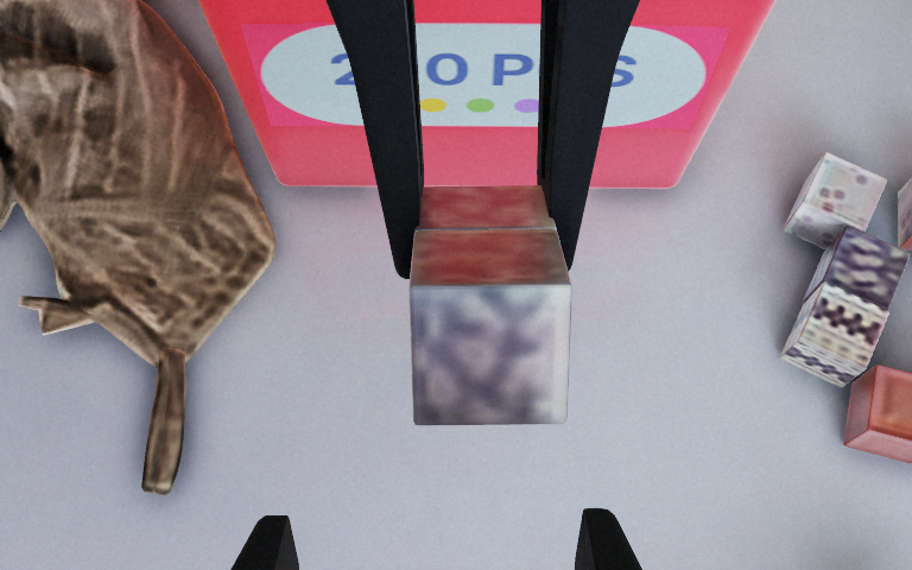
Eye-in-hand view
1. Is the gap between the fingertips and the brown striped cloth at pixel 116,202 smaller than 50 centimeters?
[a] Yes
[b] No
a
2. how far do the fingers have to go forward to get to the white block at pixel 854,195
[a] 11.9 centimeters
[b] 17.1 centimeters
b
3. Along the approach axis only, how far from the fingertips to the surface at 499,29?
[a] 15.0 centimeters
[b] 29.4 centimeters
a
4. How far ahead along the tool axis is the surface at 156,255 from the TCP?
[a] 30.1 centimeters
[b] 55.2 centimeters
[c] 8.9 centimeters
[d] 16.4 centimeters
d
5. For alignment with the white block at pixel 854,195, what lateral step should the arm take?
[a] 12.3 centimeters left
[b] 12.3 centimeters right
b
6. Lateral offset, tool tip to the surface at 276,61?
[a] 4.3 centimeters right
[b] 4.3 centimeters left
b
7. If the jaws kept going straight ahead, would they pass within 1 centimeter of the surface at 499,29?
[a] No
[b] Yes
a
